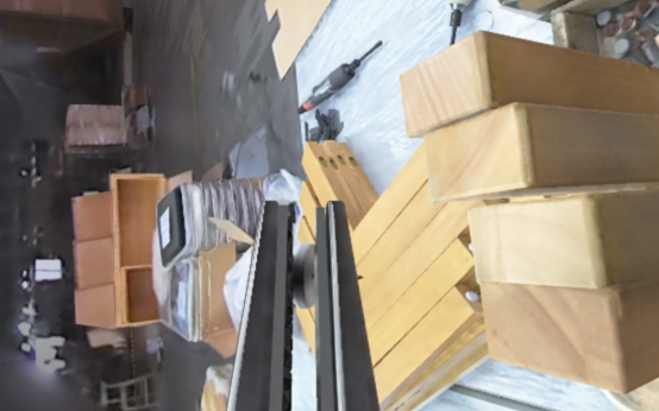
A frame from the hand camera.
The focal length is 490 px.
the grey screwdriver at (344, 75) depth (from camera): 106 centimetres
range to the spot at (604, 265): 13 centimetres
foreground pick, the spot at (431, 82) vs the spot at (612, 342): the spot at (612, 342)
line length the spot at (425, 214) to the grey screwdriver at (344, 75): 45 centimetres
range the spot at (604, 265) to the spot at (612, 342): 2 centimetres
